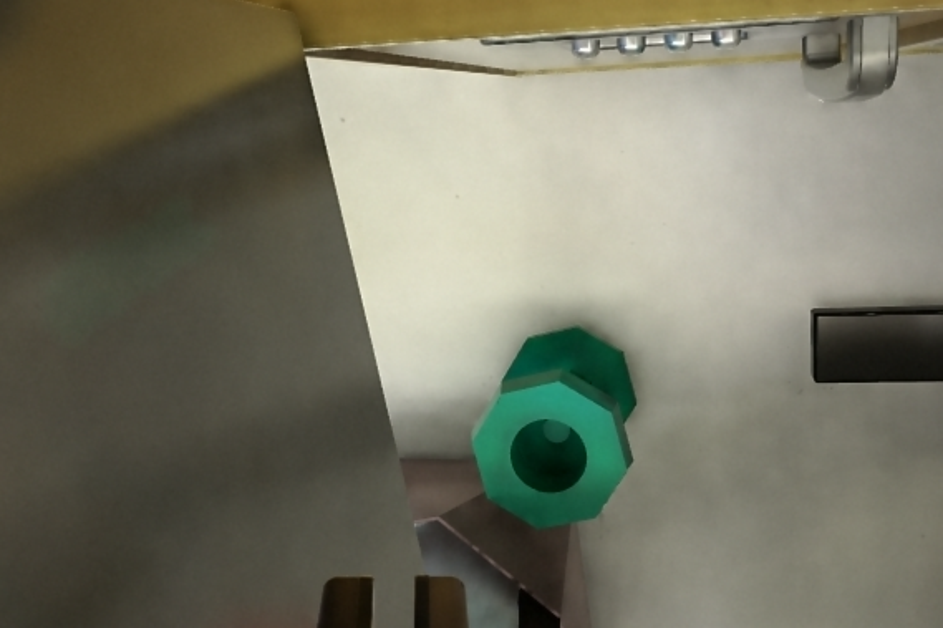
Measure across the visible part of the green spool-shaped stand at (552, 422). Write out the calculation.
Physical span: about 12.5 cm
Opposite edges: (497, 390), (628, 468)
Span in the image = sqrt((628 - 497)^2 + (468 - 390)^2) = 152 px
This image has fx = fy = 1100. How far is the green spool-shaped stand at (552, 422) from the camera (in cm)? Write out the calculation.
Depth = focal length * physical span / span in the image = 1100 * 12.5 / 152 = 90.5 cm
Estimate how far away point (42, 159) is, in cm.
19.8
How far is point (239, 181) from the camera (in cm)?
28.4
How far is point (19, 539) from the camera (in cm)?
17.1
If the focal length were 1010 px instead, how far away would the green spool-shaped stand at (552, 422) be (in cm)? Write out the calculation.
Depth = focal length * physical span / span in the image = 1010 * 12.5 / 152 = 83.1 cm
